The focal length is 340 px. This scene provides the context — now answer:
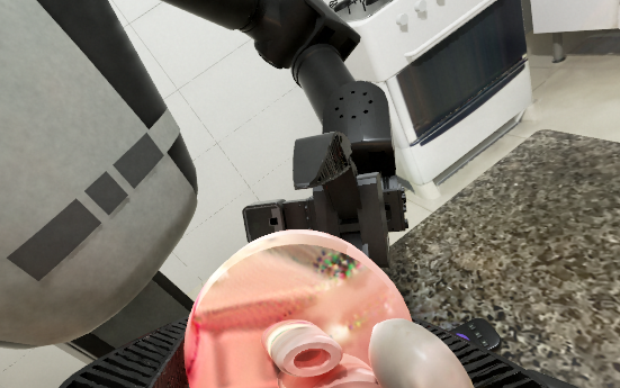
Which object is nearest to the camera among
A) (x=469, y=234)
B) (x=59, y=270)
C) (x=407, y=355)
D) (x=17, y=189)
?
(x=407, y=355)

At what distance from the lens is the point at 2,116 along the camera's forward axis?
18.6 centimetres

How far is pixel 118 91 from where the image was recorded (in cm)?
25.9

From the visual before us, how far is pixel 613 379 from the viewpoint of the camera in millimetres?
322

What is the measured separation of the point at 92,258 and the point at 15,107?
0.347 ft

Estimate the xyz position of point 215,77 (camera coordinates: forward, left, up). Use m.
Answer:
(1.648, 0.471, 0.573)

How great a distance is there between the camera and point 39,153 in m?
0.201

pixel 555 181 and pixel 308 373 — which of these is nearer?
pixel 308 373

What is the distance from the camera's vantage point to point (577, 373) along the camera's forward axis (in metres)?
0.336

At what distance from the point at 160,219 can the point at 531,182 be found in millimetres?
528

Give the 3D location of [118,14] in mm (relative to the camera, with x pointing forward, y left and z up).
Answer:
(1395, 810, 756)

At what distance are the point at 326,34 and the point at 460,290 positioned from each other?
41.9 centimetres

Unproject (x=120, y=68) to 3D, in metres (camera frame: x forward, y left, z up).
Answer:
(0.267, 0.154, 0.102)

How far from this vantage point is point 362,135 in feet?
1.211

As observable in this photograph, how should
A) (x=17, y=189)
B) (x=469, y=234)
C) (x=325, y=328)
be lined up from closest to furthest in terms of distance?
(x=325, y=328) → (x=17, y=189) → (x=469, y=234)

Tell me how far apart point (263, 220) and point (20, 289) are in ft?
0.704

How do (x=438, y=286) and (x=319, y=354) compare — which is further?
(x=438, y=286)

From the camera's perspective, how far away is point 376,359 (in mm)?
83

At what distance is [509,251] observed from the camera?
46.3 cm

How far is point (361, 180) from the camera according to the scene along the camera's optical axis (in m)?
0.278

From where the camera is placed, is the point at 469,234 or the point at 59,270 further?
the point at 469,234

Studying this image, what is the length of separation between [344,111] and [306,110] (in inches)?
62.08

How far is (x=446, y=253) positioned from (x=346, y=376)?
1.500 feet
